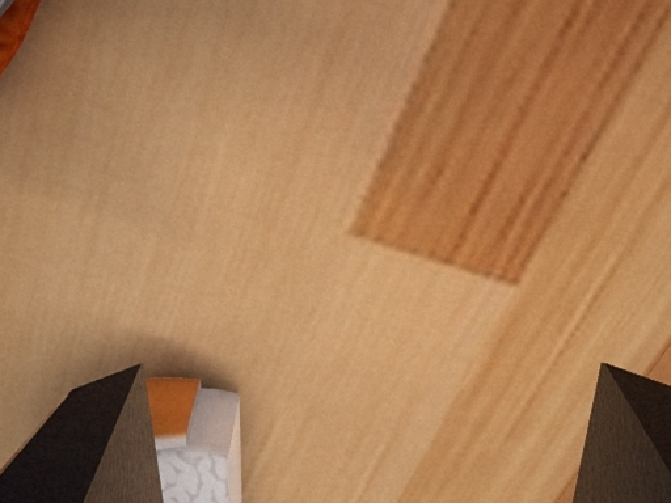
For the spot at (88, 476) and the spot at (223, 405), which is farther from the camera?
the spot at (223, 405)
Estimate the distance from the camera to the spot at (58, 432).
7.9 cm
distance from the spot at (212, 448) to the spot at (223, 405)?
1.2 cm
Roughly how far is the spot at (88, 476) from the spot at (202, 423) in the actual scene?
6.7 cm
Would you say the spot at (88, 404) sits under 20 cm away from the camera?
yes
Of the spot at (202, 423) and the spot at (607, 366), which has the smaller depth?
the spot at (607, 366)
